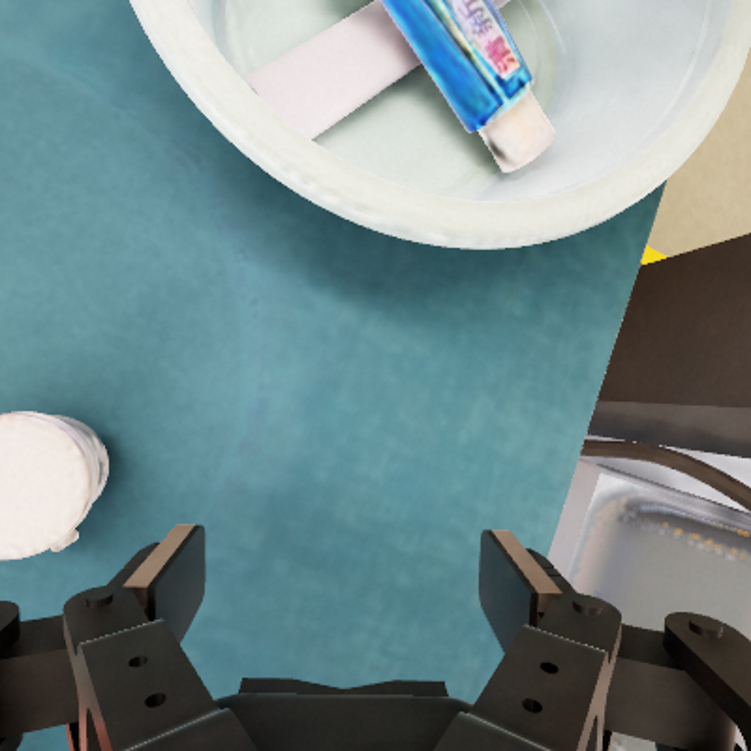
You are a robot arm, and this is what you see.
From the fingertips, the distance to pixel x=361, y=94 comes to 0.219 m.
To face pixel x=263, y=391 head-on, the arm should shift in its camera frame up.
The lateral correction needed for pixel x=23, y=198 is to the left.
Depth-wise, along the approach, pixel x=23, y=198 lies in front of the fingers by 0.107 m.
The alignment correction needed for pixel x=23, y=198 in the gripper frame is 0.148 m to the left and 0.124 m up.
